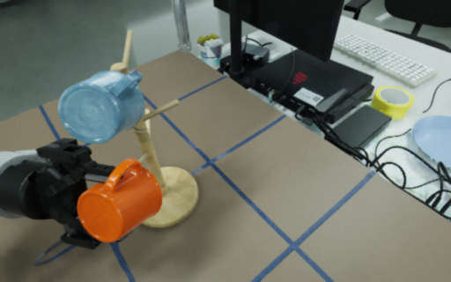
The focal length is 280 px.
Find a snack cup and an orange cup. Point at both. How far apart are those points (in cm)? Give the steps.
Snack cup: at (215, 48), depth ≈ 96.8 cm
Orange cup: at (103, 217), depth ≈ 30.4 cm
Difference across the image ≈ 41.8 cm
Depth difference = 96.8 − 30.4 = 66.4 cm
Distance = √(difference across the image² + depth difference²) = √(41.8² + 66.4²) = 78.5 cm
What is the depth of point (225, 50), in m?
1.116
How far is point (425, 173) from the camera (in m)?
0.664
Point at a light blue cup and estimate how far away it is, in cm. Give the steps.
Location: (91, 105)
Edge pixels: (63, 126), (140, 89)
Apparent size = √((140 − 63)² + (126 − 89)²) = 85 px
Actual size ≈ 9.4 cm
Depth = focal length × actual size ÷ apparent size = 280 × 9.4 ÷ 85 = 31.0 cm
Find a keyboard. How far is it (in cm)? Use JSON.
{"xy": [410, 70], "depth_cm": 92.5}
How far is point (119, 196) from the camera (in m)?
0.301
